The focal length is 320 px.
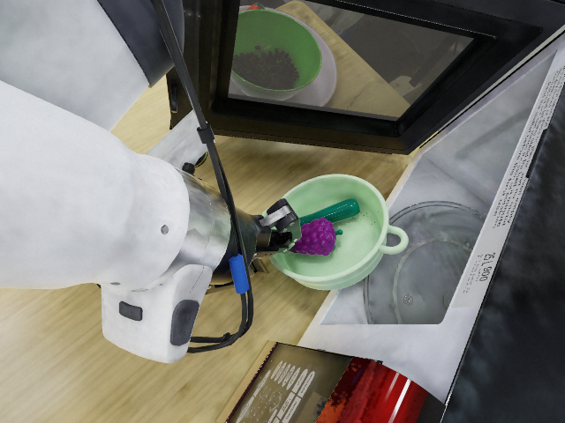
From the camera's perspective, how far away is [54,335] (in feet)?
1.18

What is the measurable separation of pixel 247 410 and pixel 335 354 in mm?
128

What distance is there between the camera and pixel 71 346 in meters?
0.36

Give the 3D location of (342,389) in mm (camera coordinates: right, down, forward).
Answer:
(29, 88, 158)

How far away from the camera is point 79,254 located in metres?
0.14

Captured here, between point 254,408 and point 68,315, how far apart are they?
251 mm

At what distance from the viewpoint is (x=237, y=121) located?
0.42m

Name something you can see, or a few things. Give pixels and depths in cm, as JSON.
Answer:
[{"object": "purple toy", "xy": [321, 237], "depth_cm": 39.2}]

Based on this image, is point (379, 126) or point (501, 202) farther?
point (379, 126)

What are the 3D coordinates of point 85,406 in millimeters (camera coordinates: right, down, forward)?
(-212, 210, 343)

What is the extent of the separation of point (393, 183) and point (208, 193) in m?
0.39

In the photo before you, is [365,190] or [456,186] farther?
[456,186]

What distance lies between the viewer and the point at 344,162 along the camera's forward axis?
530 mm

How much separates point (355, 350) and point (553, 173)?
0.599 ft

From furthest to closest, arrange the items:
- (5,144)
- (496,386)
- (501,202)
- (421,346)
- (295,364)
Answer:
(295,364) → (501,202) → (421,346) → (496,386) → (5,144)

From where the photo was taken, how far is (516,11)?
284 millimetres

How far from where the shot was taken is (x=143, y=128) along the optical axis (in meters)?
0.47

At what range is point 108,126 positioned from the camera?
0.21 m
